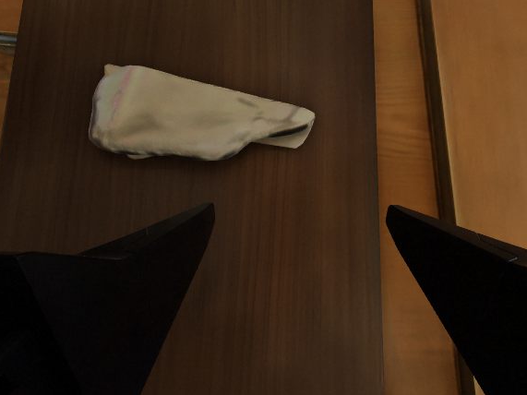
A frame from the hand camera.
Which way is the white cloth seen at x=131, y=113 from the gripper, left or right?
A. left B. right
A.
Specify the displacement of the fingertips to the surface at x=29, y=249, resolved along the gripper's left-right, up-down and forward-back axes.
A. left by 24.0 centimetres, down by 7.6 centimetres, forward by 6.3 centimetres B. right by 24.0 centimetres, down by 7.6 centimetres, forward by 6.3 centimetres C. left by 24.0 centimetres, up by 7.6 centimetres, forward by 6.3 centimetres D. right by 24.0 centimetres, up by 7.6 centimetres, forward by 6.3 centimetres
A.
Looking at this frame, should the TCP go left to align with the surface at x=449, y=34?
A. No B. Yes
A.
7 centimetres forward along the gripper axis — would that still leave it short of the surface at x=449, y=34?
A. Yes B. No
A.
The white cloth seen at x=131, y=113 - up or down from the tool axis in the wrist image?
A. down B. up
B.
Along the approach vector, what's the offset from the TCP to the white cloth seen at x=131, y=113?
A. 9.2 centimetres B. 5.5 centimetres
A.
